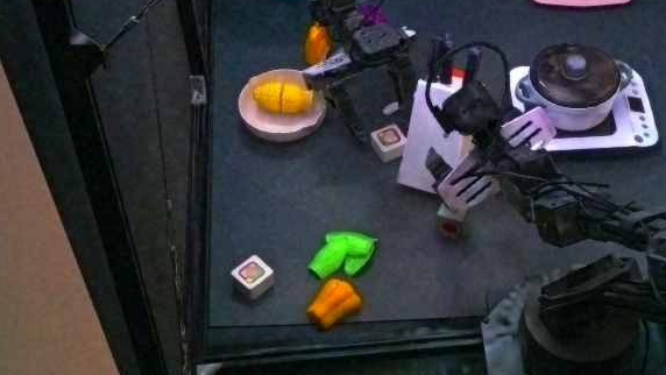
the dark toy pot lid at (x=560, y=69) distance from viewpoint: 5 feet
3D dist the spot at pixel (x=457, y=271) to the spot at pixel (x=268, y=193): 1 foot
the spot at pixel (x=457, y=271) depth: 5 feet
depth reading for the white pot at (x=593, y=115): 5 feet
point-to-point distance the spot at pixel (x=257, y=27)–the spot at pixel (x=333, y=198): 1 foot
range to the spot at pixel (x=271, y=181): 5 feet
